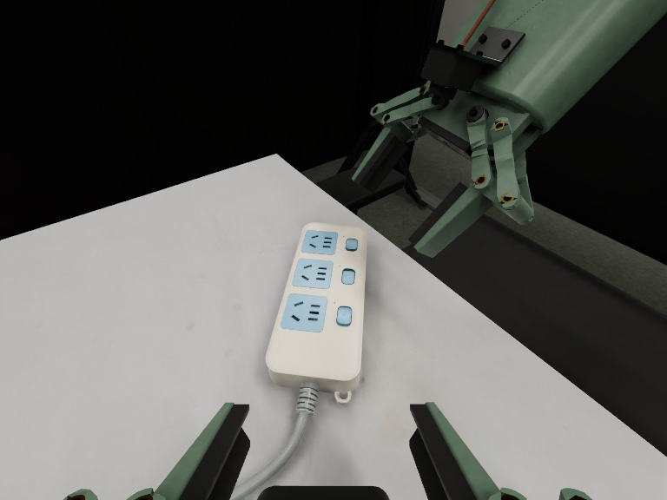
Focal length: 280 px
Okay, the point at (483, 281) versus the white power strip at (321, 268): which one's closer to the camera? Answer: The white power strip at (321, 268)
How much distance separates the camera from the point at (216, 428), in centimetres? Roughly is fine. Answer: 12 centimeters
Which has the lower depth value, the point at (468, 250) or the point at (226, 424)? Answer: The point at (226, 424)
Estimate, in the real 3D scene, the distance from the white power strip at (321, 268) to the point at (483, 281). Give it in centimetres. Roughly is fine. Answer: 41 centimeters
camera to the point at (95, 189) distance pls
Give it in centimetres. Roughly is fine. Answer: 103 centimeters
